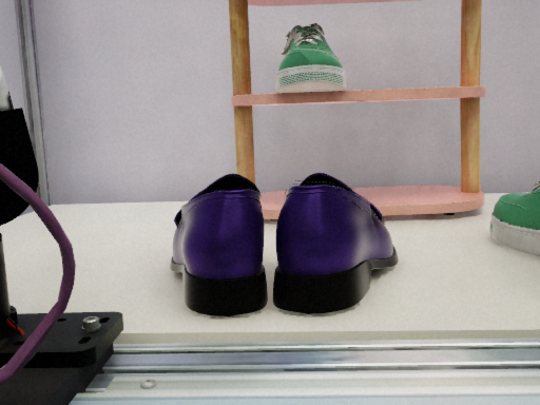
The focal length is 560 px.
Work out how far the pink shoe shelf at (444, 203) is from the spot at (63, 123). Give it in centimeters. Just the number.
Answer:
76.4
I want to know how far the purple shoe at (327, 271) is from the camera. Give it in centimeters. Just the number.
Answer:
44.9
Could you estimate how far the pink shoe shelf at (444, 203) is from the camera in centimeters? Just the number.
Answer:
83.1
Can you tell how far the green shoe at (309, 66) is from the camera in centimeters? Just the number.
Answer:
72.0
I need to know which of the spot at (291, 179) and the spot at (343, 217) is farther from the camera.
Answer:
spot at (291, 179)
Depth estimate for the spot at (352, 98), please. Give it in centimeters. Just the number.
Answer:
81.1
